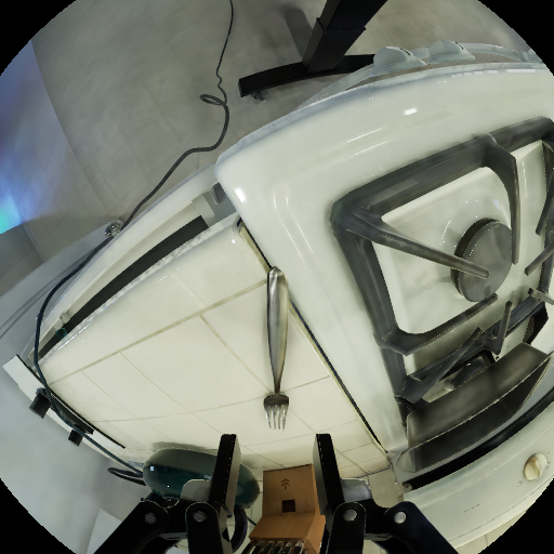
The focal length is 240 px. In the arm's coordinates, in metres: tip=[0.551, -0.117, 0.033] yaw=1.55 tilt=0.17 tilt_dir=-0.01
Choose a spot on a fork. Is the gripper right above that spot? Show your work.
Fork: pixel (279, 293)
Where the gripper would land: (276, 343)
Offset right in the picture ≈ 0.002 m
Offset up in the picture ≈ 0.038 m
Picture right, in the arm's axes = (cos(yaw), sin(yaw)) = (cos(1.55), sin(1.55)) = (0.021, 1.000)
Picture up, in the arm's axes = (-sin(yaw), cos(yaw)) = (-1.000, 0.021)
Move = offset right × picture right + offset up × picture up = 0.002 × (0.021, 1.000) + 0.038 × (-1.000, 0.021) = (-0.038, 0.003) m
New position = tip + move = (0.551, -0.117) + (-0.038, 0.003) = (0.513, -0.114) m
Distance to move = √((-0.038)² + 0.003²) = 0.038 m
Lined up (within 0.02 m)? 0.038 ≥ 0.02, so no
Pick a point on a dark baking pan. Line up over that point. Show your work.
Dark baking pan: pixel (464, 405)
Where the gripper would land: (276, 343)
Offset right in the picture ≈ 0.196 m
Offset up in the picture ≈ -0.077 m
Picture right, in the arm's axes = (cos(yaw), sin(yaw)) = (cos(1.55), sin(1.55)) = (0.021, 1.000)
Picture up, in the arm's axes = (-sin(yaw), cos(yaw)) = (-1.000, 0.021)
Move = offset right × picture right + offset up × picture up = 0.196 × (0.021, 1.000) + (-0.077) × (-1.000, 0.021) = (0.081, 0.194) m
New position = tip + move = (0.551, -0.117) + (0.081, 0.194) = (0.632, 0.077) m
Distance to move = √(0.081² + 0.194²) = 0.210 m
Lined up before the move (within 0.02 m)? 0.210 ≥ 0.02, so no
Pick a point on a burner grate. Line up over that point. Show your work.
Burner grate: pixel (416, 181)
Where the gripper would land: (276, 343)
Offset right in the picture ≈ 0.081 m
Offset up in the picture ≈ 0.115 m
Picture right, in the arm's axes = (cos(yaw), sin(yaw)) = (cos(1.55), sin(1.55)) = (0.021, 1.000)
Picture up, in the arm's axes = (-sin(yaw), cos(yaw)) = (-1.000, 0.021)
Move = offset right × picture right + offset up × picture up = 0.081 × (0.021, 1.000) + 0.115 × (-1.000, 0.021) = (-0.113, 0.083) m
New position = tip + move = (0.551, -0.117) + (-0.113, 0.083) = (0.438, -0.034) m
Distance to move = √((-0.113)² + 0.083²) = 0.140 m
Lined up before the move (within 0.02 m)? 0.140 ≥ 0.02, so no
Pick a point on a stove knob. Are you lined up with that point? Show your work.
Stove knob: pixel (394, 56)
Where the gripper would land: (276, 343)
Offset right in the picture ≈ 0.099 m
Offset up in the picture ≈ 0.227 m
Picture right, in the arm's axes = (cos(yaw), sin(yaw)) = (cos(1.55), sin(1.55)) = (0.021, 1.000)
Picture up, in the arm's axes = (-sin(yaw), cos(yaw)) = (-1.000, 0.021)
Move = offset right × picture right + offset up × picture up = 0.099 × (0.021, 1.000) + 0.227 × (-1.000, 0.021) = (-0.225, 0.104) m
New position = tip + move = (0.551, -0.117) + (-0.225, 0.104) = (0.326, -0.013) m
Distance to move = √((-0.225)² + 0.104²) = 0.248 m
Lined up (within 0.02 m)? 0.248 ≥ 0.02, so no
